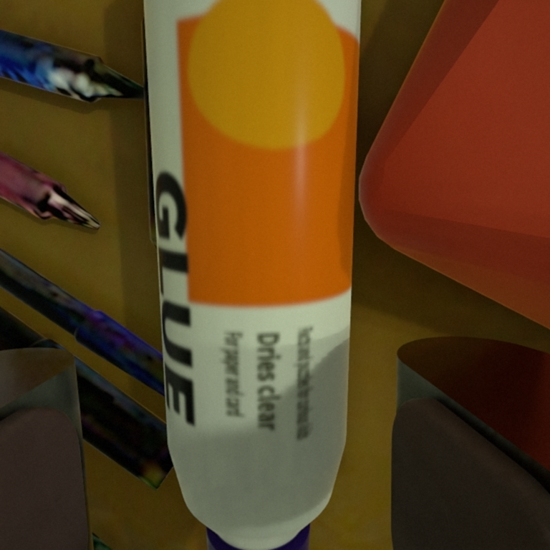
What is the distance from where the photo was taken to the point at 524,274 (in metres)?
0.062

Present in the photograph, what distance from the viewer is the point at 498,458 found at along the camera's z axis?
1.56 inches

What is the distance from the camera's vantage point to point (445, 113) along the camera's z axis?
6.7 cm

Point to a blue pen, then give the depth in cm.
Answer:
[56,59], 9.6 cm

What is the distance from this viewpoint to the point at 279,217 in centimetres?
6.7

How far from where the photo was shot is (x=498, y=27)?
2.46 inches

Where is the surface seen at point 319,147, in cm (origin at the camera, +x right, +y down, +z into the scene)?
(0.7, -1.9, 6.7)

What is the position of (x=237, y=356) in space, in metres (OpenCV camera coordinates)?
(-0.006, 0.013, 0.071)

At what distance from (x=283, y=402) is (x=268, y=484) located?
0.049 feet

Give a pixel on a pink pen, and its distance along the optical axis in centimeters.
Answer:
(26,195), 10.3 centimeters

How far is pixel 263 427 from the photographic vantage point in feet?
0.240

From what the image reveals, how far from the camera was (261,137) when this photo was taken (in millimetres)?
64

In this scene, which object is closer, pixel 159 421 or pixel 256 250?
pixel 256 250

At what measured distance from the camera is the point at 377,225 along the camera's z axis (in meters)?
0.080

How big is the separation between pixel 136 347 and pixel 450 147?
82 mm

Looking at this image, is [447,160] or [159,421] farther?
[159,421]

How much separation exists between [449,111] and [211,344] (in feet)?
0.169

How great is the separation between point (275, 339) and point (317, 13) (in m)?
0.049

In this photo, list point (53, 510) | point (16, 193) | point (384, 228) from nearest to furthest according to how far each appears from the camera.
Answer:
point (53, 510), point (384, 228), point (16, 193)
